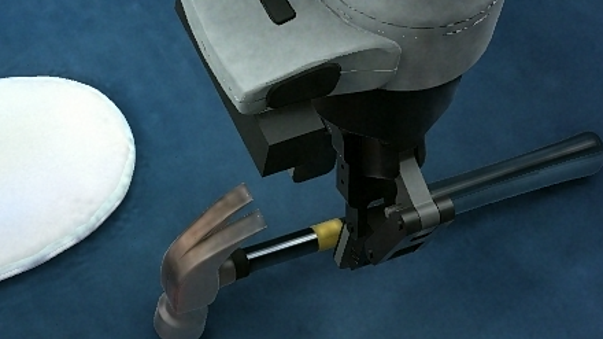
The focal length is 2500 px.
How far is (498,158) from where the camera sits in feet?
4.154

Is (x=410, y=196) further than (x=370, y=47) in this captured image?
Yes

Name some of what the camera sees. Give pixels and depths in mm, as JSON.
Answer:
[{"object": "white shoe insole", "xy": [66, 151], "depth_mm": 1249}]

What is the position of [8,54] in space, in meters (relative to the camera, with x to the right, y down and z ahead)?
(-0.151, -0.060, 1.291)

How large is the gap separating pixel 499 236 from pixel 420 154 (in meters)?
0.172

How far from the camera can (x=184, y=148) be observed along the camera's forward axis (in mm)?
1266

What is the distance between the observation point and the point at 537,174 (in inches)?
48.57

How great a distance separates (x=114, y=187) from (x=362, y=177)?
16.9 centimetres

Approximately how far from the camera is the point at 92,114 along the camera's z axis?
126.2 cm

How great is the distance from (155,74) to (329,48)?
30.7cm

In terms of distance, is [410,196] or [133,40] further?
[133,40]

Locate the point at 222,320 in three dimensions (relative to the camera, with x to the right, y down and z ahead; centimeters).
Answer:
(-3.8, 7.4, 121.9)

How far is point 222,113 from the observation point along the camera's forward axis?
1276 millimetres

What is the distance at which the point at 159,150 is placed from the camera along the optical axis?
1265mm

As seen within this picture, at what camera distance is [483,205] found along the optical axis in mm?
1233

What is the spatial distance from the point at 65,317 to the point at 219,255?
0.111m

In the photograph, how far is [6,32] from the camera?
1.298 m

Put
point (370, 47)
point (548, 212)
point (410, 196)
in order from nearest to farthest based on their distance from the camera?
point (370, 47) < point (410, 196) < point (548, 212)
